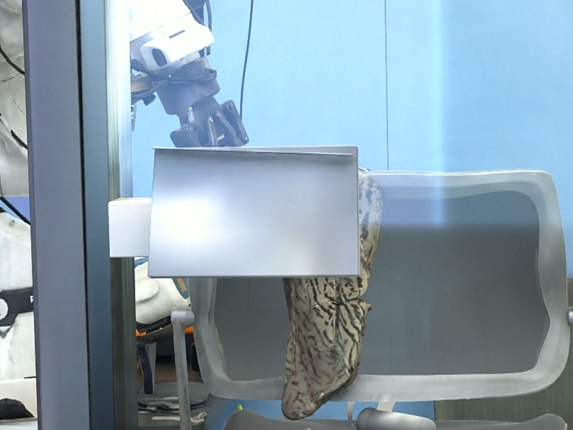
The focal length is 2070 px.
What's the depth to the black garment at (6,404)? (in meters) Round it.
2.6

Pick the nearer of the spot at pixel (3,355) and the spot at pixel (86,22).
spot at pixel (86,22)

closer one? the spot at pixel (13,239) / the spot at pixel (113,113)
spot at pixel (113,113)

